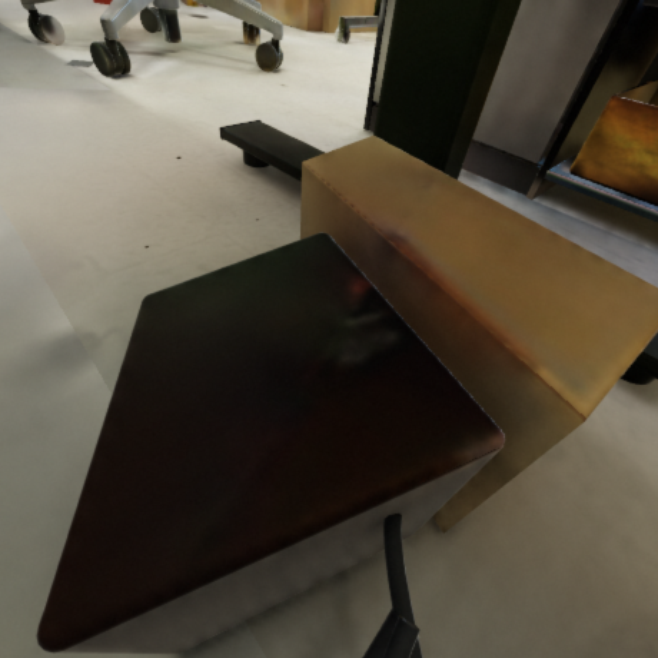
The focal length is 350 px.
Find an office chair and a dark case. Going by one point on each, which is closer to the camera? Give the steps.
Office chair: at (109, 65), depth ≈ 74.7 cm
Dark case: at (305, 374), depth ≈ 12.8 cm
Comparison: 12.8 < 74.7
Closer: dark case
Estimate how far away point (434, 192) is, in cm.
20.1
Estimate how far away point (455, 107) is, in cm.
28.0
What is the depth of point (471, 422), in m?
0.12
